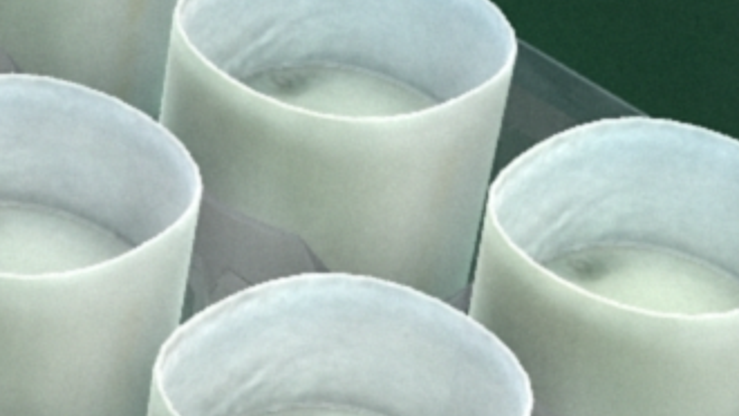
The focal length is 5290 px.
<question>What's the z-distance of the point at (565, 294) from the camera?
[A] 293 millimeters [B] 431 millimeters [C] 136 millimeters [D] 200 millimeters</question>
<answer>[B]</answer>
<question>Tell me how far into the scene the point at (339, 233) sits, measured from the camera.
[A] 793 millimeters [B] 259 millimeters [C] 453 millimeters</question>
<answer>[C]</answer>
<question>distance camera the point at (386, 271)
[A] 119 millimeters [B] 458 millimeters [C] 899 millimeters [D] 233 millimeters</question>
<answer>[B]</answer>
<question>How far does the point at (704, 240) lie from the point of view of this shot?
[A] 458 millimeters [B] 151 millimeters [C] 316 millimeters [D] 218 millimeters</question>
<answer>[A]</answer>
